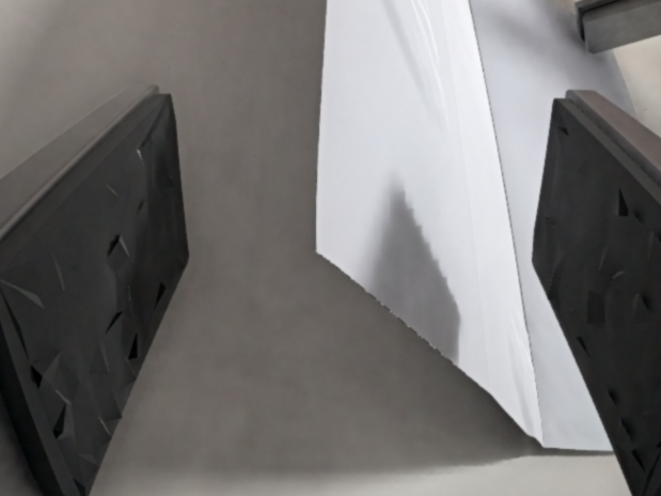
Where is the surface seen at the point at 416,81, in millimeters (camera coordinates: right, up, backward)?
(14, 27, -97)

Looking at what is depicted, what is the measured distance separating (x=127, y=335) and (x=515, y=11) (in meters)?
0.223

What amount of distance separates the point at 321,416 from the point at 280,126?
6.6cm

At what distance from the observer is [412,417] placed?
0.123 m

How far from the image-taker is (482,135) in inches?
5.88

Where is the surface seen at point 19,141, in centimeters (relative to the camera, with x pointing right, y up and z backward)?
(-5.8, 1.8, -10.4)

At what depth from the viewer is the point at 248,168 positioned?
129 mm

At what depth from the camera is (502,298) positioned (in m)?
0.122

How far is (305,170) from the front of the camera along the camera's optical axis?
138mm

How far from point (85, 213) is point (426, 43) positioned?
0.078m

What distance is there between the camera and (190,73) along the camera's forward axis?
0.132 m

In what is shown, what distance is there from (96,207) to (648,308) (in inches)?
1.87

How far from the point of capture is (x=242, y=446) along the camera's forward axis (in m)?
0.103

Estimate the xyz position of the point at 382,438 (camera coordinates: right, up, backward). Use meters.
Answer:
(0.010, -0.038, -0.117)

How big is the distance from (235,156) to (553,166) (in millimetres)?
75

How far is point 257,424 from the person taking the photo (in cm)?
10.6

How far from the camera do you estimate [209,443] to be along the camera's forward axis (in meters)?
0.100
